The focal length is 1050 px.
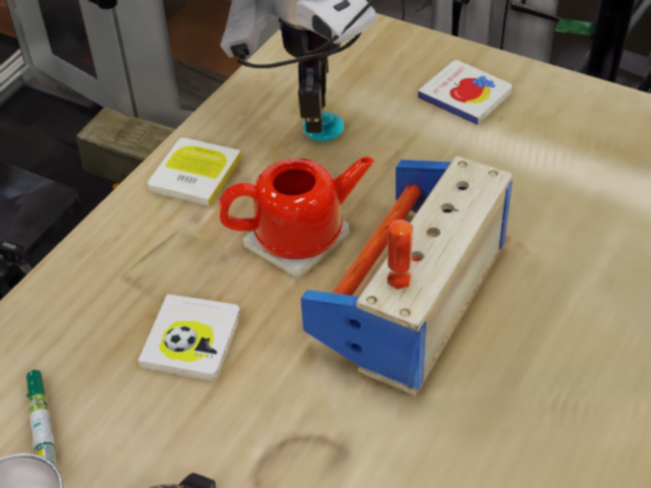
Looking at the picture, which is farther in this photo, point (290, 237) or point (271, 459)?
point (290, 237)

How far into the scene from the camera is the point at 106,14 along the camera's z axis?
2530 mm

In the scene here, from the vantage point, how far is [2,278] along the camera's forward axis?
1.494 meters

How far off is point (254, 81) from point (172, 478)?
2.150 feet

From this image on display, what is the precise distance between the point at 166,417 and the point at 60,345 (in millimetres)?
166

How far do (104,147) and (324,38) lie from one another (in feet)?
4.755

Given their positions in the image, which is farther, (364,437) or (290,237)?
(290,237)

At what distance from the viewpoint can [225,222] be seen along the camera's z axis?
1234 millimetres

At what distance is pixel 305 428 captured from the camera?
43.26 inches

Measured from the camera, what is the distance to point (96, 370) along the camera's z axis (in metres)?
1.163

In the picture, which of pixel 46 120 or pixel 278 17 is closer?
pixel 278 17

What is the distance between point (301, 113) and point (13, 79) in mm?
1824

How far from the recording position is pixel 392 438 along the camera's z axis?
1086mm

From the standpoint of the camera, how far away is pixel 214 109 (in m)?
1.474

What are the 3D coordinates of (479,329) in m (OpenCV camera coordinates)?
(0.174, 0.097, 1.181)

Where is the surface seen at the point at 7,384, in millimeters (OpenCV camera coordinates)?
(-351, 155, 1154)

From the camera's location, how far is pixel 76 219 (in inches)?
102.49
